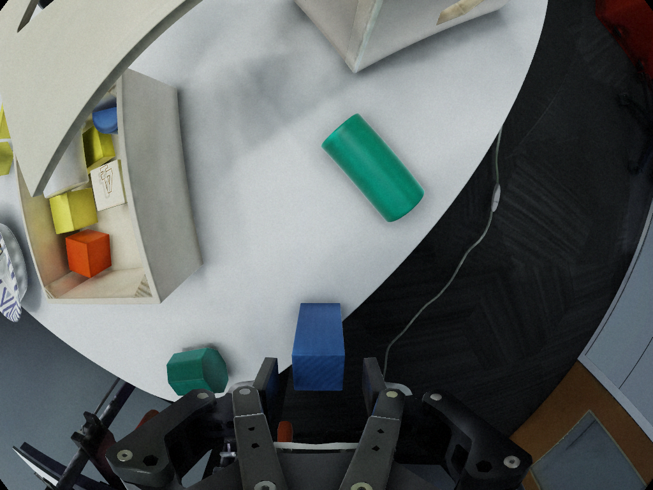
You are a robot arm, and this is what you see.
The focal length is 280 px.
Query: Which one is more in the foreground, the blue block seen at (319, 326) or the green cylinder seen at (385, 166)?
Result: green cylinder
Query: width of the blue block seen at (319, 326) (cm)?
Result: 2.9
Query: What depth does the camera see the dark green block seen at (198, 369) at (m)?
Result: 0.183
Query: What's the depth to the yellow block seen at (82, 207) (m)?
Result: 0.158
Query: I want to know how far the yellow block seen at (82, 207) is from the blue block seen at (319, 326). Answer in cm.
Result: 20.6
